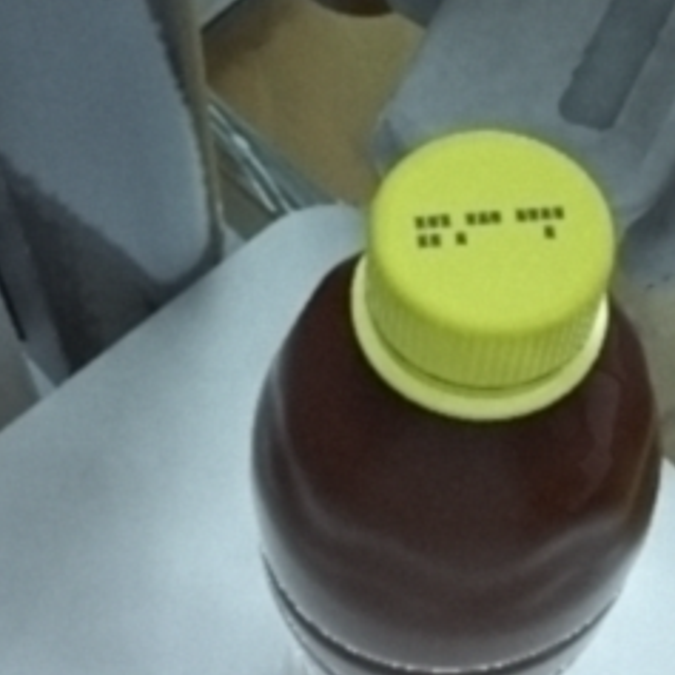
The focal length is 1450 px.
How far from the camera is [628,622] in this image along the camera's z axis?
0.38m

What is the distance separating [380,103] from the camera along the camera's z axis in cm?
137.2

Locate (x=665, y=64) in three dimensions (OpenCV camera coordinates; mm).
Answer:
(85, -71, 373)

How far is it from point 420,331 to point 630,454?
0.148 feet

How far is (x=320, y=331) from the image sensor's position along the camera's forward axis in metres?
0.20

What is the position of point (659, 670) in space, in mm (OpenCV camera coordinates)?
(82, 85, 369)

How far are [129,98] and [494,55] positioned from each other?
0.10 meters

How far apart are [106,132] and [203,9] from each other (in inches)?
38.03

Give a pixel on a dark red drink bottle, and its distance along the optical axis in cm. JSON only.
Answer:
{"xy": [394, 659], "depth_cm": 21.7}

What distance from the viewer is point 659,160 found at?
0.36 metres

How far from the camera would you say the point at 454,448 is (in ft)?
0.61

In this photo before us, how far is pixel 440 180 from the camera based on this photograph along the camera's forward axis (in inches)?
6.81

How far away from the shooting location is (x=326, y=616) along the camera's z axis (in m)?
0.22

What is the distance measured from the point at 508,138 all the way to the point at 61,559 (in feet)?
0.80

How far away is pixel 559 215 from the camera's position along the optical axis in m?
0.17
